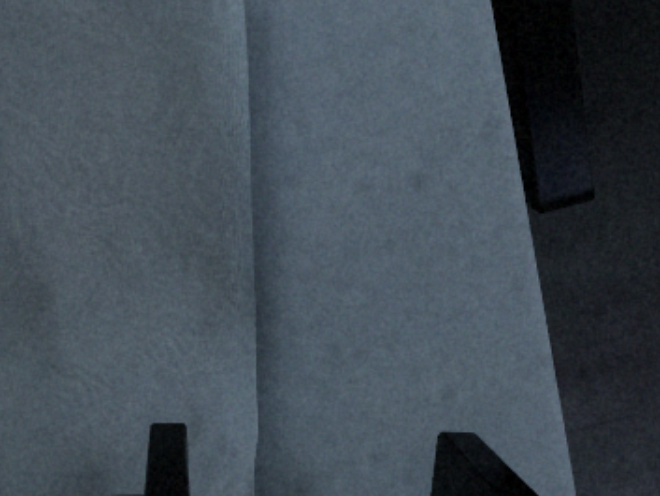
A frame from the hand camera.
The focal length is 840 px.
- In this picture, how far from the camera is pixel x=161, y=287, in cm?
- About 19.3 cm
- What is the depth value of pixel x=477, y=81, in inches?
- About 8.3 in
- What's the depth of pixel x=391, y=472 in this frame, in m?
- About 0.225 m
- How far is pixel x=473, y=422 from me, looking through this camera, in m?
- About 0.227 m
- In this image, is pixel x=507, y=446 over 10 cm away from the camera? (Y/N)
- Y
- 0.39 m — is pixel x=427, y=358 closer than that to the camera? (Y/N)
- Y
